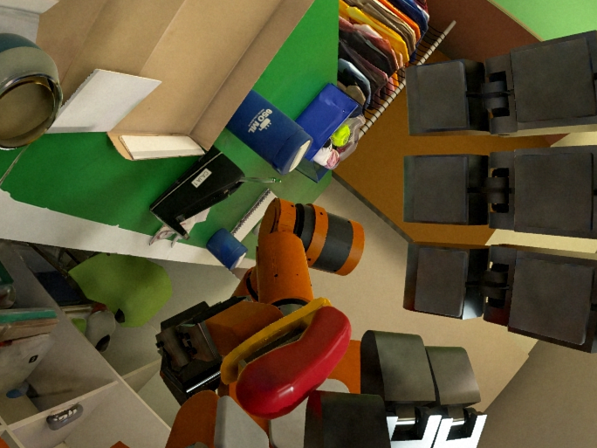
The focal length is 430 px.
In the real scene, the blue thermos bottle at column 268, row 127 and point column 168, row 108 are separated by 18.4 centimetres, point to point.
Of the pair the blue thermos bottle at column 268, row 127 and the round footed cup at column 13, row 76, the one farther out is the blue thermos bottle.
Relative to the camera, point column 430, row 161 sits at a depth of 17.1 centimetres.
